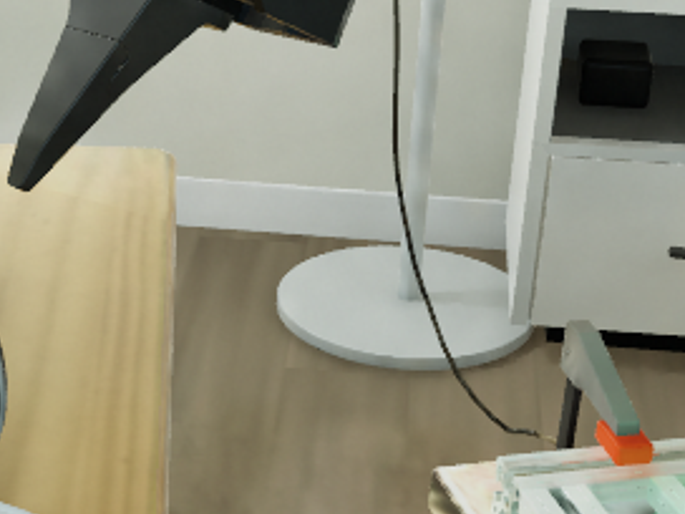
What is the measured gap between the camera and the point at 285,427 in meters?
2.494

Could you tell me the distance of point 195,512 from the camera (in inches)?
89.72

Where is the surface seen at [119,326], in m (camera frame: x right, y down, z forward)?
(-0.079, 0.024, 0.647)

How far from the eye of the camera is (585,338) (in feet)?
3.524

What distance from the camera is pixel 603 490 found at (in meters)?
1.007

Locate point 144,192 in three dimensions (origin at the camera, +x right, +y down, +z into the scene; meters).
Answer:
(-0.082, -0.027, 0.761)

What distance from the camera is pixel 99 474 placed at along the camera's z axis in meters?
0.553

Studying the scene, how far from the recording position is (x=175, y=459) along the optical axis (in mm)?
2394

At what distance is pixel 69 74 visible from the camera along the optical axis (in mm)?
540

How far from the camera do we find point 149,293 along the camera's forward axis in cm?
67.3

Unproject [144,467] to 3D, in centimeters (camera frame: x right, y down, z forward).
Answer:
(-6.1, 6.5, 55.9)

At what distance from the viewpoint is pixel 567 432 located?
110.3cm
